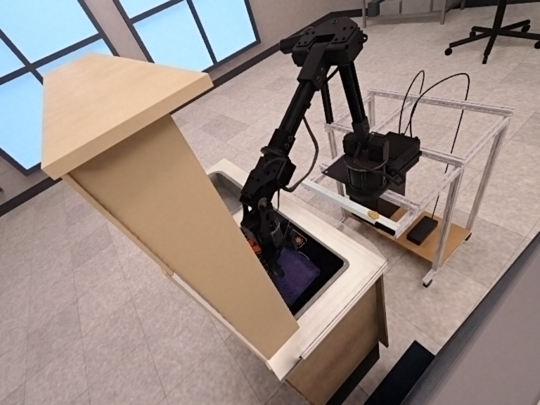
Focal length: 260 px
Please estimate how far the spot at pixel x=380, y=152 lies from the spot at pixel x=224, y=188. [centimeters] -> Approx. 52.8 cm
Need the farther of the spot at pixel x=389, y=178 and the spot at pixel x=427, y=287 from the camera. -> The spot at pixel x=427, y=287
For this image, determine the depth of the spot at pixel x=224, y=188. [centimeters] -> Approx. 91.3 cm
